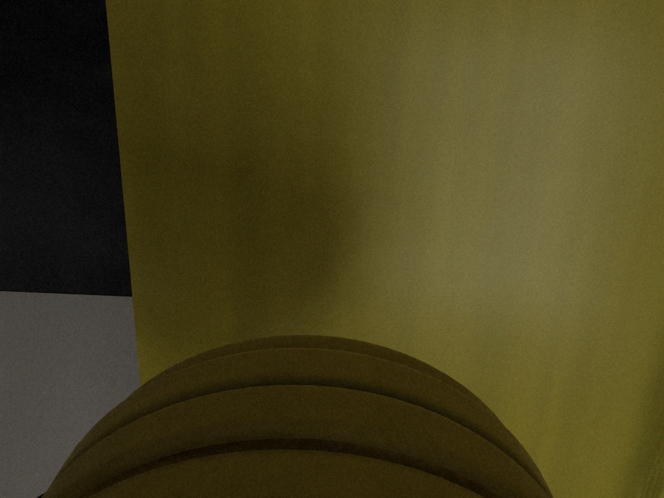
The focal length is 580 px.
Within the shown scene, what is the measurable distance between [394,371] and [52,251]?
71.1 centimetres

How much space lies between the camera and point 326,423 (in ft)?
0.203

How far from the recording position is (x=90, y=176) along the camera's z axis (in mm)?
667

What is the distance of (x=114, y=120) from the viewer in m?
0.646

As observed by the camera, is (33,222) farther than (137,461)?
Yes

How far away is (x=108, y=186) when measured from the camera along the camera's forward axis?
2.201 feet

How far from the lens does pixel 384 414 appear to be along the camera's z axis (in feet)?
0.213

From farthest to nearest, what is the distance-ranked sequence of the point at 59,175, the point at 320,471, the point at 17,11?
1. the point at 59,175
2. the point at 17,11
3. the point at 320,471

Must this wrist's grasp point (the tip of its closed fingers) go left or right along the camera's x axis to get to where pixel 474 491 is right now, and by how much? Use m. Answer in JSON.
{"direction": "right", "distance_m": 0.020}

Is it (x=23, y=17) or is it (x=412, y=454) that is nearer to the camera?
(x=412, y=454)

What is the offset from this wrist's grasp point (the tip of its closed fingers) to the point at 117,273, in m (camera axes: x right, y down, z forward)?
(-0.256, -0.017, 0.607)

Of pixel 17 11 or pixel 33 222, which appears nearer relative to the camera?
pixel 17 11

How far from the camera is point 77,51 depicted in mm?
621

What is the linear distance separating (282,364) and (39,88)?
66.9 cm

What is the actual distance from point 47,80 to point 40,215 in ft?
0.510

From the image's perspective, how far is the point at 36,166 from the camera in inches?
26.09

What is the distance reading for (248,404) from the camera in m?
0.065

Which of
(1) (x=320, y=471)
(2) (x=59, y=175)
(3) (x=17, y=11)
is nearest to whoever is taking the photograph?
(1) (x=320, y=471)

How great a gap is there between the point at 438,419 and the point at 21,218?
2.373 ft

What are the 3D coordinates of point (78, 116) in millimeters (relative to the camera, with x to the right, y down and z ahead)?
(-280, -146, 644)

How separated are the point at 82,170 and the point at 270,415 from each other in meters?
0.672

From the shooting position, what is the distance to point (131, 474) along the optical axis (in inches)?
2.47

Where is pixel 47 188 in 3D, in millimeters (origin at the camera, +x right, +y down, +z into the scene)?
(-327, -70, 671)

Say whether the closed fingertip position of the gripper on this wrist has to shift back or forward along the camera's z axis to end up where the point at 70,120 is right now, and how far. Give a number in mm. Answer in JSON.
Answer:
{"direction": "forward", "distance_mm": 545}

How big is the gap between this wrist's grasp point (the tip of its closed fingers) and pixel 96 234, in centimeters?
65.4

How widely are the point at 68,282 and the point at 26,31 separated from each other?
287 mm

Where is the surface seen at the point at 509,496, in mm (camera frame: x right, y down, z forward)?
(20, 27, 64)
